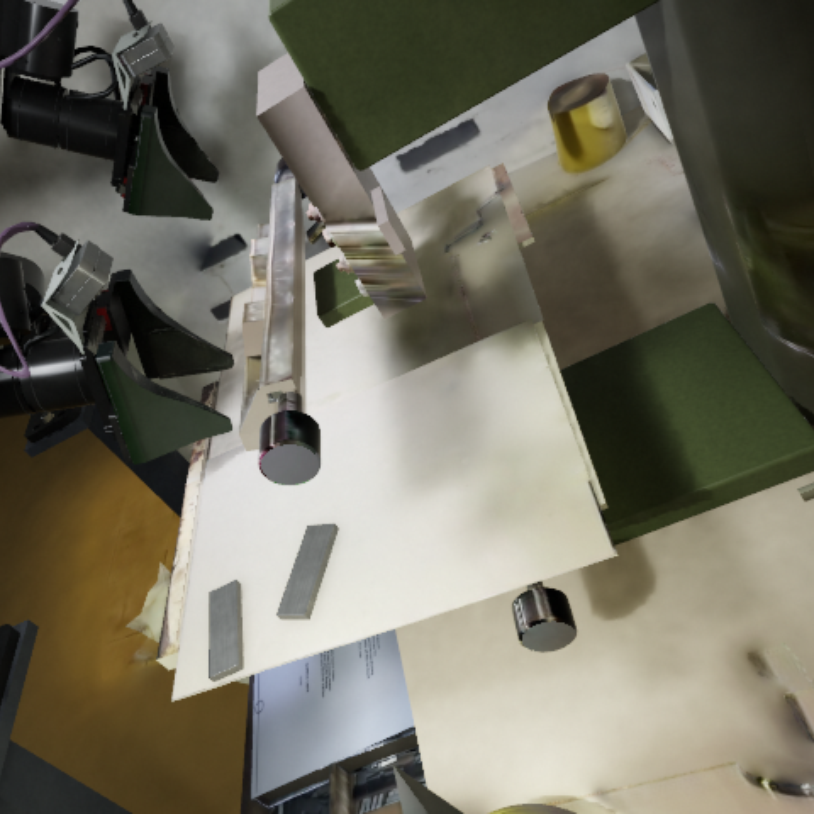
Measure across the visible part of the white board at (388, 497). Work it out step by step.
Physical size ≈ 29.1 cm
Edge pixels: (191, 564), (574, 436)
Apparent size = √((574 − 191)² + (564 − 436)²) = 404 px
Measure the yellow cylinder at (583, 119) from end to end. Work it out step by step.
Physical size ≈ 10.0 cm
Edge pixels: (572, 79), (598, 166)
Apparent size = √((598 − 572)² + (166 − 79)²) = 91 px
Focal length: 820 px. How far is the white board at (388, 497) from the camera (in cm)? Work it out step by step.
Depth = focal length × physical size / apparent size = 820 × 29.1 / 404 = 59.1 cm
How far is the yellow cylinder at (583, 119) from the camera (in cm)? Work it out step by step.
Depth = focal length × physical size / apparent size = 820 × 10.0 / 91 = 90.1 cm
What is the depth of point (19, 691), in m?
0.622
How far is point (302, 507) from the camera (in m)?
0.597
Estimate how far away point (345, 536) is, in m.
0.554
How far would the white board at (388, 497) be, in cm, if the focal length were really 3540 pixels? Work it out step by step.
Depth = focal length × physical size / apparent size = 3540 × 29.1 / 404 = 255.0 cm
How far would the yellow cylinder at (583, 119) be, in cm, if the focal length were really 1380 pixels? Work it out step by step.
Depth = focal length × physical size / apparent size = 1380 × 10.0 / 91 = 151.6 cm
